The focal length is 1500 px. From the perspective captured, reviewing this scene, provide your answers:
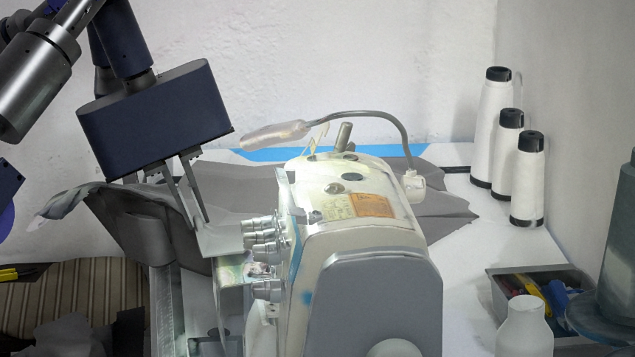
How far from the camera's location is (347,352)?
4.824 feet

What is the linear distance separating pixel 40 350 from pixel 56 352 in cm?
2.3

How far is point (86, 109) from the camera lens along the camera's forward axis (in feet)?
5.58

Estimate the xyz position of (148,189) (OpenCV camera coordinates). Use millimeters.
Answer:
(-225, 15, 1999)

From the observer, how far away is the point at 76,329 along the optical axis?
207.8cm

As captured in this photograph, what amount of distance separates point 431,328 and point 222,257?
1.138 feet

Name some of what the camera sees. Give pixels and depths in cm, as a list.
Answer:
- white thread spool [531, 199]: 205.0 cm
- white bottle [515, 336]: 150.5 cm
- gooseneck lamp [287, 128]: 156.4 cm

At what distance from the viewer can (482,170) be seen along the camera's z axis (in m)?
2.20

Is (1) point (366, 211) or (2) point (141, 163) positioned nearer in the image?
(1) point (366, 211)

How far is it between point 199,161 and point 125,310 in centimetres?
24.8

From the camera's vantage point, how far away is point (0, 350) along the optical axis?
7.017 ft

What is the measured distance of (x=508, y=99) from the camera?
7.094ft

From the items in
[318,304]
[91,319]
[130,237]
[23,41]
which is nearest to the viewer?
[318,304]

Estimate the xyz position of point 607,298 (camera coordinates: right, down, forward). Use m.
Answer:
(0.289, 0.119, 1.488)

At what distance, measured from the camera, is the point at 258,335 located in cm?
156.7

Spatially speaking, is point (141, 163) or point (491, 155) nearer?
point (141, 163)

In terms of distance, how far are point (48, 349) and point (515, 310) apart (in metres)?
0.77

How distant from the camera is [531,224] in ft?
6.76
